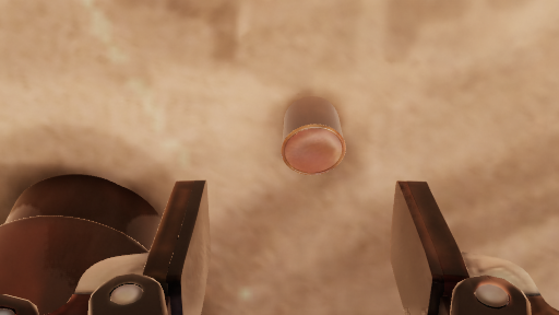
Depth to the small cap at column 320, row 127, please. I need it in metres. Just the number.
0.185
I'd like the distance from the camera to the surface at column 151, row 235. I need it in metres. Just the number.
0.220
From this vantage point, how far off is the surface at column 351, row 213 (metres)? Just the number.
0.227
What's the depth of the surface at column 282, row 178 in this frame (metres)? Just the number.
0.218
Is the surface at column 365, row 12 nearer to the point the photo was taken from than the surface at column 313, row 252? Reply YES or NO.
YES.
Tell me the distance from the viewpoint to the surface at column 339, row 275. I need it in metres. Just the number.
0.253
